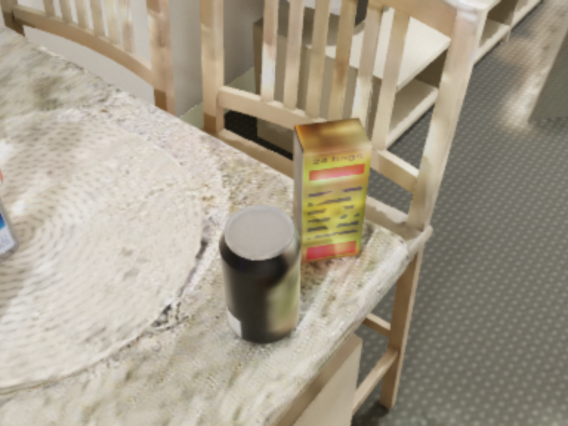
farthest of the wooden chair at column 457, row 73 and the black can at column 262, row 255 = The wooden chair.
point column 253, row 389 camera range = 22 in.
point column 351, row 160 depth value = 22 in.
nearer to lens (point column 447, row 30 / point column 440, row 352) = Point column 447, row 30.
estimated depth of point column 76, row 314 = 24 in.
point column 451, row 413 distance to camera = 62 in.
measured depth of point column 256, row 157 = 47 in.
